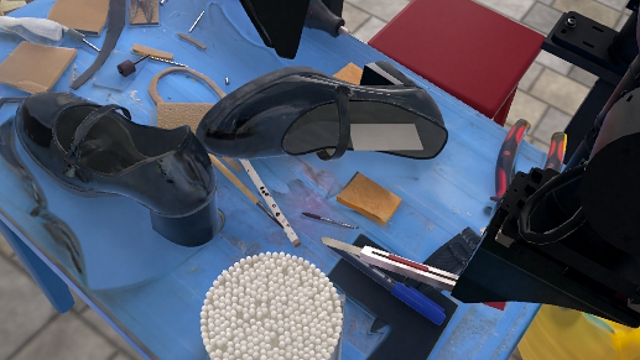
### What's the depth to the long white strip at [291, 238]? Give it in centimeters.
52.1 cm

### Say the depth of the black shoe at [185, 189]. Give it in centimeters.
44.6 cm

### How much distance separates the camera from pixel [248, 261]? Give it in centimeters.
42.6 cm

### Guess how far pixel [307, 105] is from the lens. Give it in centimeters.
52.4 cm

